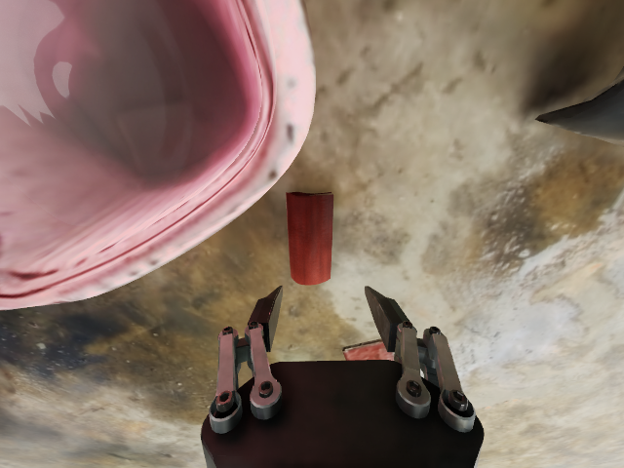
In camera coordinates, the spot at pixel 208,453 has a depth of 0.064 m.
Of the spot at pixel 371,372 and the red curved strip seen at 301,234, the one with the larger depth is the red curved strip seen at 301,234.
The image puts the spot at pixel 313,92 at a depth of 0.070 m.
The depth of the spot at pixel 286,402 is 0.077 m.
The distance separating the spot at pixel 371,372 and the red curved strip seen at 301,234 is roughly 0.134 m.
In this image, the depth of the spot at pixel 477,440 is roughly 0.065 m.
The distance from the spot at pixel 208,453 to the spot at pixel 477,440 is 0.082 m.
